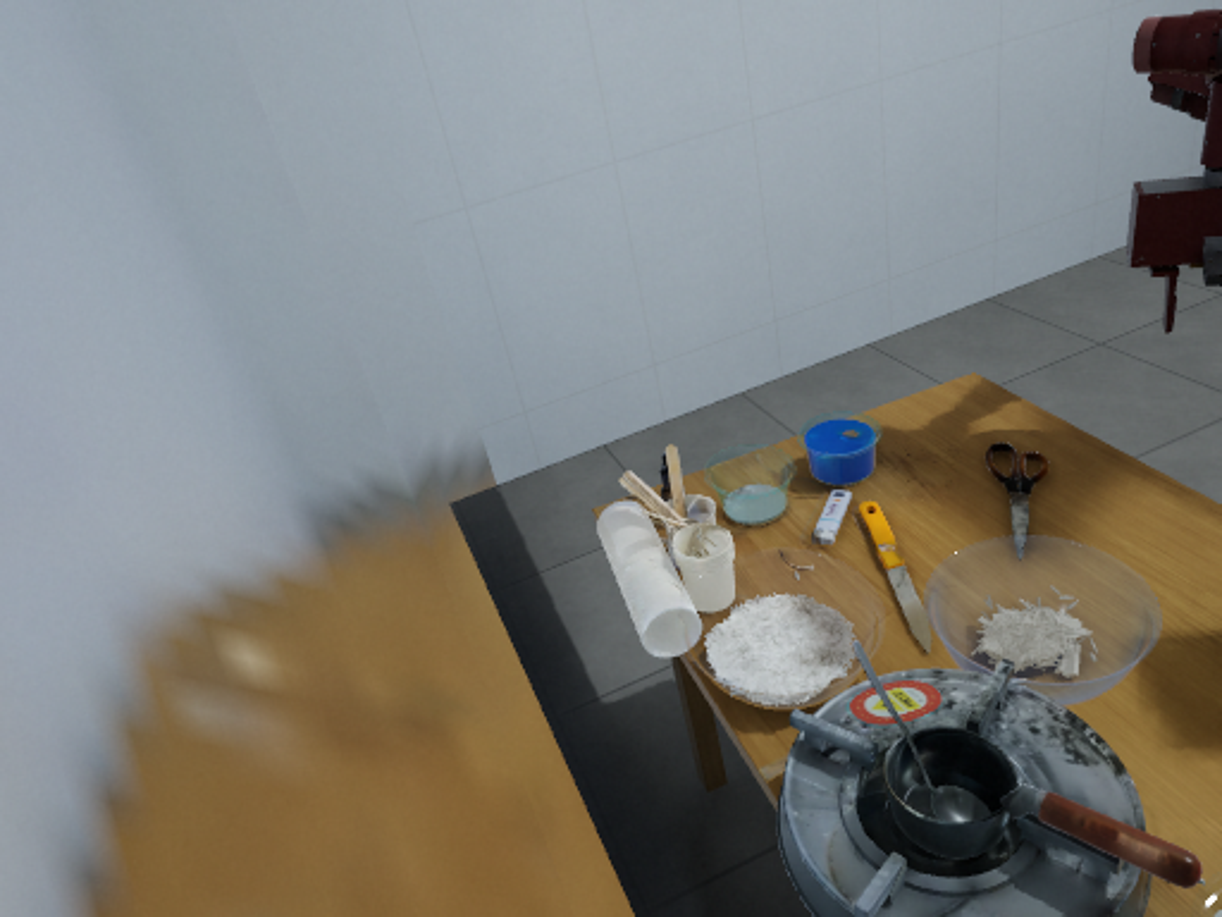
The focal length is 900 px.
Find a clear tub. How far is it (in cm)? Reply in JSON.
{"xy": [741, 476], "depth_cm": 114.9}
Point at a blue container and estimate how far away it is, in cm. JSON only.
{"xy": [853, 459], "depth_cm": 110.0}
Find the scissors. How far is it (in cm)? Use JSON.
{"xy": [1017, 519], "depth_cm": 99.4}
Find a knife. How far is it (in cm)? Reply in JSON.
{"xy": [912, 614], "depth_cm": 90.8}
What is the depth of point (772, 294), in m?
2.30
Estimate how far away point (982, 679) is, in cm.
74.0
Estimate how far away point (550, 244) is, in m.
2.02
